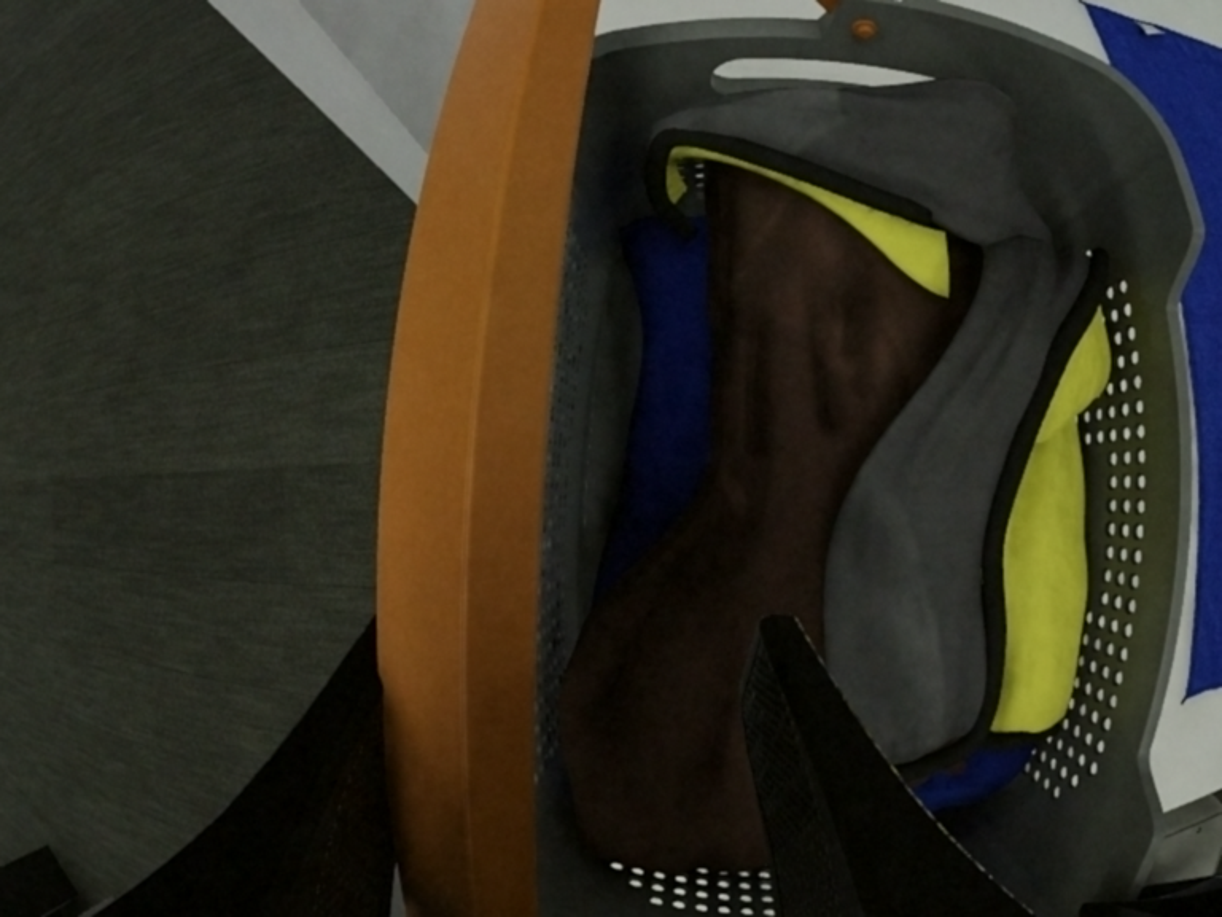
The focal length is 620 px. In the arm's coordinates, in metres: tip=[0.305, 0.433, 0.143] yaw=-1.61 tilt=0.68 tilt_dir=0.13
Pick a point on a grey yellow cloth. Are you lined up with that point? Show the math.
Grey yellow cloth: pixel (898, 586)
Where the gripper would land if lowered vertically: (657, 543)
Gap right in the image ~ 0.096 m
Gap up in the image ~ -0.010 m
Image right, in the arm's axes = (cos(yaw), sin(yaw)) = (cos(-1.61), sin(-1.61)) = (-0.039, -0.999)
Image up, in the arm's axes = (-sin(yaw), cos(yaw)) = (0.999, -0.039)
Move = gap right * image right + gap up * image up = 0.096 * (-0.039, -0.999) + (-0.010) * (0.999, -0.039) = (-0.014, -0.096) m
New position = tip + move = (0.305, 0.433) + (-0.014, -0.096) = (0.291, 0.337) m
Length of the move = sqrt((-0.014)**2 + (-0.096)**2) = 0.097 m
Lined up (within 0.02 m)? 0.097 >= 0.02, so no
